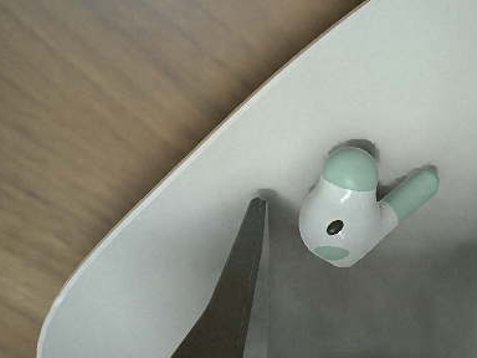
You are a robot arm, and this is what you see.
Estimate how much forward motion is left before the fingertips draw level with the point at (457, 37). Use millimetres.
12mm.
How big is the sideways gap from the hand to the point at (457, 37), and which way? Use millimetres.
Right by 13mm.
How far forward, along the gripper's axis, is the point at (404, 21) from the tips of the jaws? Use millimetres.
8mm.
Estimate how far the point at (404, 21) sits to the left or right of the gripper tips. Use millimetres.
Right by 2mm.
